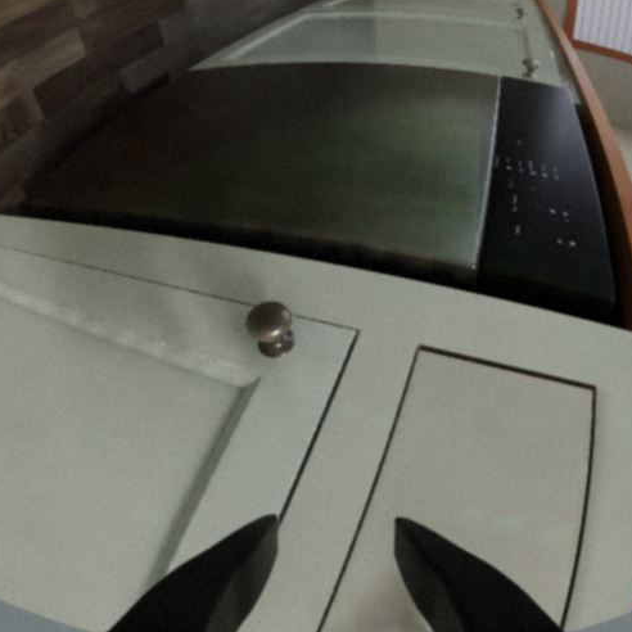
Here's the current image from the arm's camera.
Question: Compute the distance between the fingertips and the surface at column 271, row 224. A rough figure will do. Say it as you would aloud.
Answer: eleven inches

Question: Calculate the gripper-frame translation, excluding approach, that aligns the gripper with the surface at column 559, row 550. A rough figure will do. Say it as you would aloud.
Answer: five inches to the right; two inches down

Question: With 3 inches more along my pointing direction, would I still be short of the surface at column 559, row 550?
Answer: no

